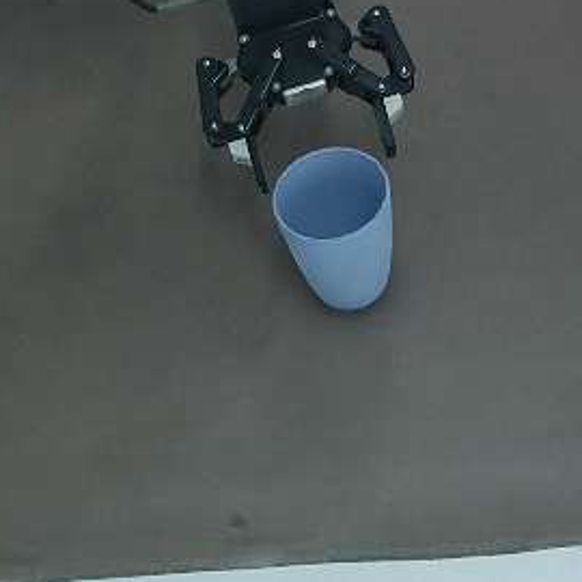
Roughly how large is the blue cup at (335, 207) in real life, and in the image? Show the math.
Real size ≈ 11.4 cm
Edge pixels: (308, 153), (379, 293)
Size in pixels = √((379 - 308)² + (293 - 153)²) = 157 px
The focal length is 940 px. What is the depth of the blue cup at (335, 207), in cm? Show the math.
Depth = focal length × real size / size in pixels = 940 × 11.4 / 157 = 68.3 cm
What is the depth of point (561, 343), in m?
0.650
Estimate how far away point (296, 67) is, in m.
0.659
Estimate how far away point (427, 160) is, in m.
0.754
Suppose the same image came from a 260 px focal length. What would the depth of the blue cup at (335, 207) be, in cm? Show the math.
Depth = focal length × real size / size in pixels = 260 × 11.4 / 157 = 18.9 cm
